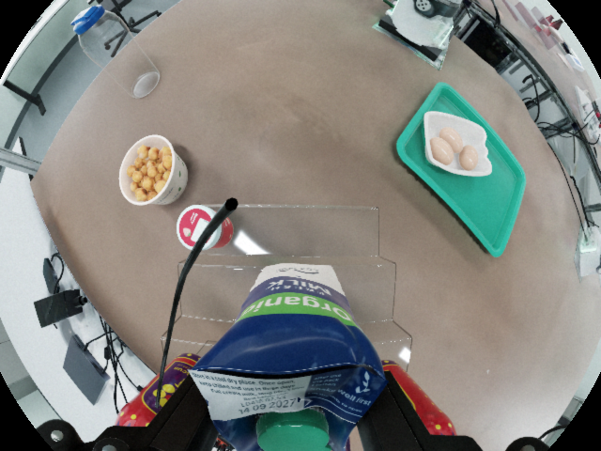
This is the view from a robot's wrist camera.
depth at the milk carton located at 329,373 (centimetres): 6.0
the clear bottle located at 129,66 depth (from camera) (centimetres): 27.8
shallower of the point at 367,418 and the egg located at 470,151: point at 367,418
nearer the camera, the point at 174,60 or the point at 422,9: point at 422,9
